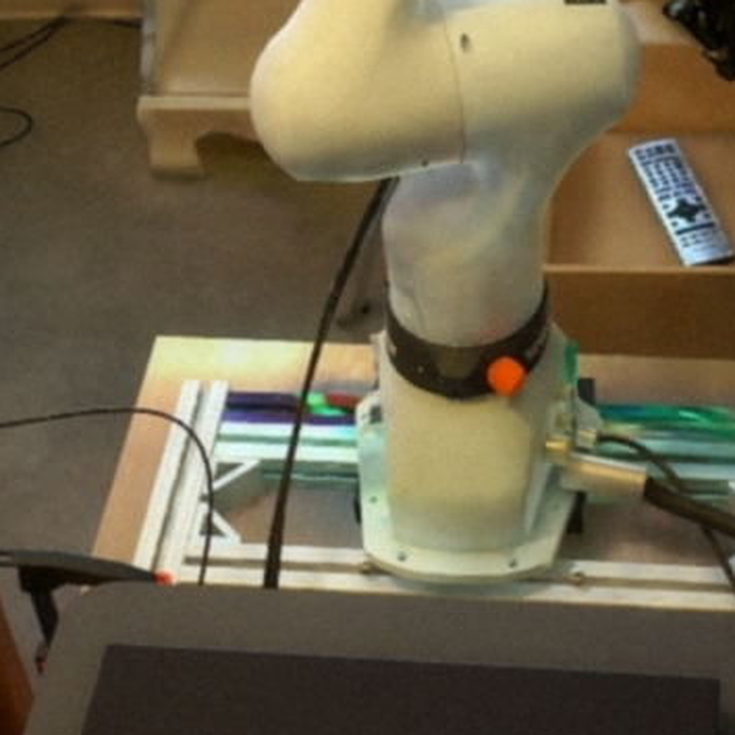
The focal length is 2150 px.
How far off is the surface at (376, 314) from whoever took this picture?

2.89 m

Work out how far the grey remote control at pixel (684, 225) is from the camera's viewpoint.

2.03 m

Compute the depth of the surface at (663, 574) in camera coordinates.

1.54 m

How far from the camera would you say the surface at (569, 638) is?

1.29 m

